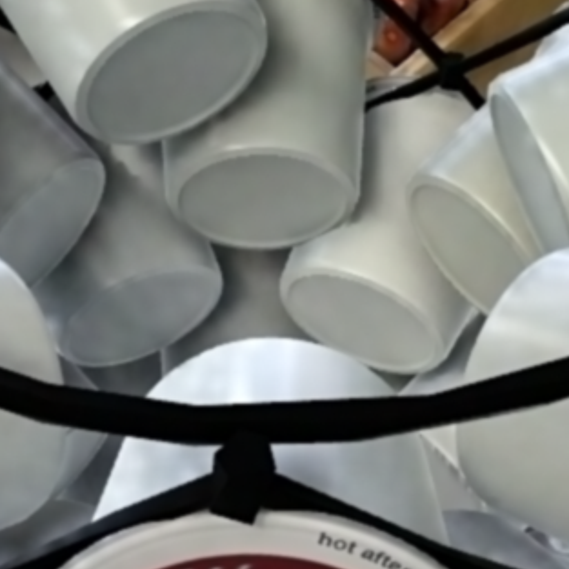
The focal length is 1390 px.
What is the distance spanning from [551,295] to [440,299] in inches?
3.93

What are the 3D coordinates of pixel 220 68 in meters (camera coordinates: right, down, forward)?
(-0.011, -0.037, 0.237)

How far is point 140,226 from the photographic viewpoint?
266mm

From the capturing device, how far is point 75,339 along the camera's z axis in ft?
0.899

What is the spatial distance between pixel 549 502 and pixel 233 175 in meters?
0.109

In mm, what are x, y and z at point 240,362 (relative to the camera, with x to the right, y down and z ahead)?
(-5, 9, 155)

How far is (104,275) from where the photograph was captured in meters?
0.262

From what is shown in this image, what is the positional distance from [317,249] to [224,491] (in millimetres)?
157

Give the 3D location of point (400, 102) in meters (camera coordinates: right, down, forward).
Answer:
(0.023, -0.037, 0.281)

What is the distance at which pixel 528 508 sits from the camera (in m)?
0.170

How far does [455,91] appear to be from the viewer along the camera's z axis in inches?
10.93

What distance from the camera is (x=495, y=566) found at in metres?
0.130

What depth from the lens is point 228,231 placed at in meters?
0.273

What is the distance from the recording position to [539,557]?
177 mm

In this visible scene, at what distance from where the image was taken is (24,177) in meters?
0.229
